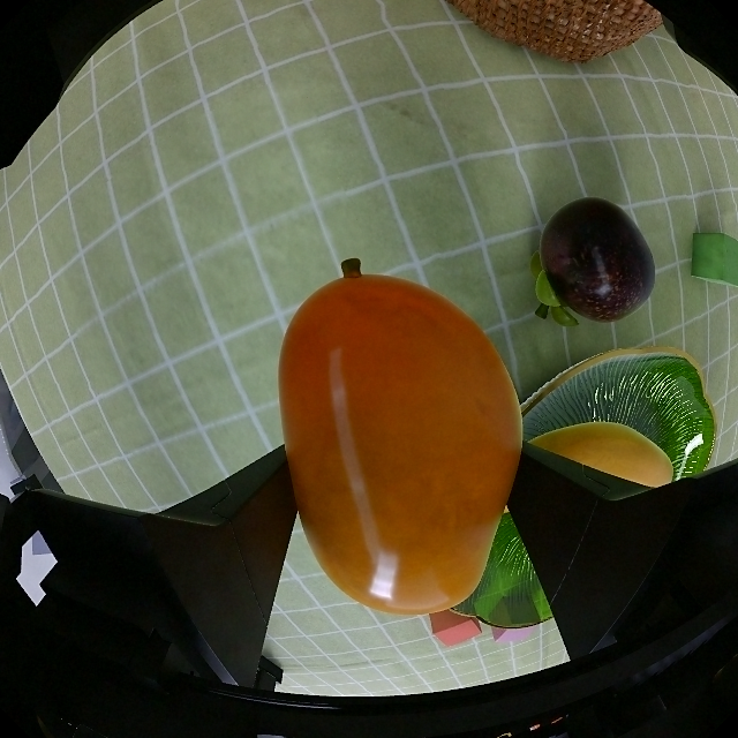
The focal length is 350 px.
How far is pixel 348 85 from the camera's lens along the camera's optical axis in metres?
0.144

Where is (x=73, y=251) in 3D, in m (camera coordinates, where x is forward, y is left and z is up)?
(0.163, 0.199, 0.079)

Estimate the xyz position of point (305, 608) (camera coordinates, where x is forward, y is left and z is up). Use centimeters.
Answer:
(25.2, 5.7, -21.2)

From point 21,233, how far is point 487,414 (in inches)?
12.88

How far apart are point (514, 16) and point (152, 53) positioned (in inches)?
8.75

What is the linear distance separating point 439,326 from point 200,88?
20.7cm

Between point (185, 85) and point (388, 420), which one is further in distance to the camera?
point (185, 85)

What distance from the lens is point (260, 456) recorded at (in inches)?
8.03

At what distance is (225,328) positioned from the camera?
0.593 feet

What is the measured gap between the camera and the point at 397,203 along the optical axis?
16.5 centimetres

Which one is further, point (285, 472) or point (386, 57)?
point (386, 57)

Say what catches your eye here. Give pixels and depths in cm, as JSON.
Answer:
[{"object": "orange yellow mango", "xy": [384, 519], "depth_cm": 6.9}, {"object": "dark purple mangosteen", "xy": [584, 251], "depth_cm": 12.1}]

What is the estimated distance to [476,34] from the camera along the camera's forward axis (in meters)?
0.131

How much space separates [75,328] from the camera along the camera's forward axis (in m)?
0.178

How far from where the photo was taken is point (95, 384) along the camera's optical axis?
0.620ft

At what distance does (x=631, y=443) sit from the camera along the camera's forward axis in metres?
0.169

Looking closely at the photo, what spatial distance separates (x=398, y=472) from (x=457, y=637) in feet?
0.867
